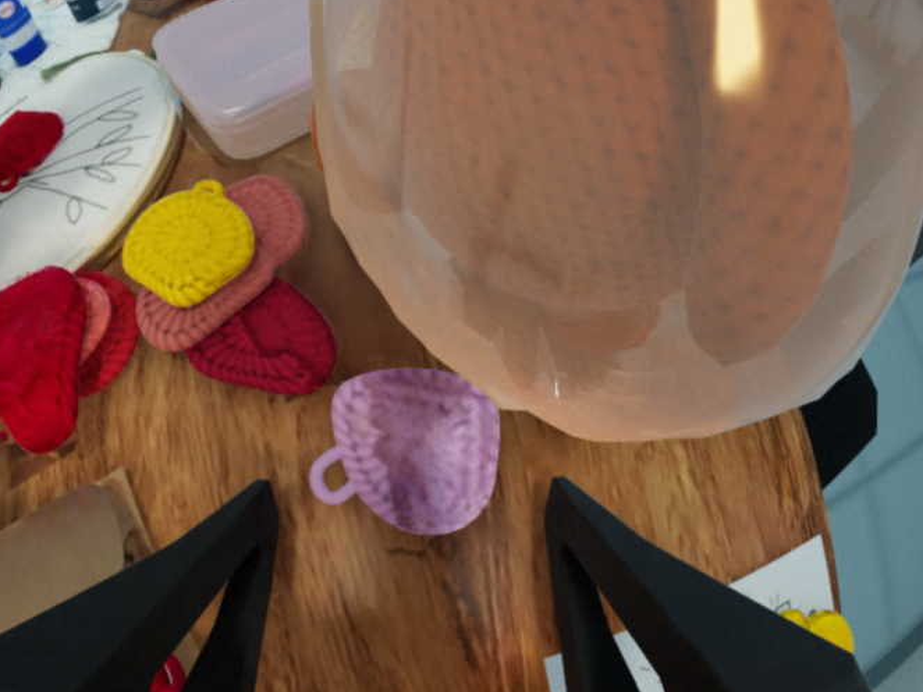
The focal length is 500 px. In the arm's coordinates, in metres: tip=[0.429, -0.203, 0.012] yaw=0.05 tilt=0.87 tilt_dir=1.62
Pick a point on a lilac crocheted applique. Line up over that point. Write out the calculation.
Lilac crocheted applique: pixel (440, 428)
Going straight down, the gripper lands at: (411, 506)
Error right in the picture ≈ 0.007 m
Error up in the picture ≈ 0.020 m
Picture right, in the arm's axes = (cos(yaw), sin(yaw)) = (cos(0.05), sin(0.05)) = (0.999, 0.050)
Picture up, in the arm's axes = (-sin(yaw), cos(yaw)) = (-0.050, 0.999)
Move = error right · picture right + error up · picture up = 0.007 · (0.999, 0.050) + 0.020 · (-0.050, 0.999) = (0.006, 0.020) m
New position = tip + move = (0.429, -0.203) + (0.006, 0.020) = (0.435, -0.183) m
Length of the move = √(0.006² + 0.020²) = 0.021 m
Lined up before the move (within 0.02 m)? 0.021 ≥ 0.02, so no
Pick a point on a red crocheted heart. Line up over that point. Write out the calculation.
Red crocheted heart: pixel (21, 158)
Going straight down, the gripper lands at: (411, 506)
Error right in the picture ≈ -0.168 m
Error up in the picture ≈ 0.131 m
Picture right, in the arm's axes = (cos(yaw), sin(yaw)) = (cos(0.05), sin(0.05)) = (0.999, 0.050)
Picture up, in the arm's axes = (-sin(yaw), cos(yaw)) = (-0.050, 0.999)
Move = error right · picture right + error up · picture up = -0.168 · (0.999, 0.050) + 0.131 · (-0.050, 0.999) = (-0.174, 0.122) m
New position = tip + move = (0.429, -0.203) + (-0.174, 0.122) = (0.255, -0.081) m
Length of the move = √((-0.174)² + 0.122²) = 0.213 m
Lined up before the move (within 0.02 m)? 0.213 ≥ 0.02, so no
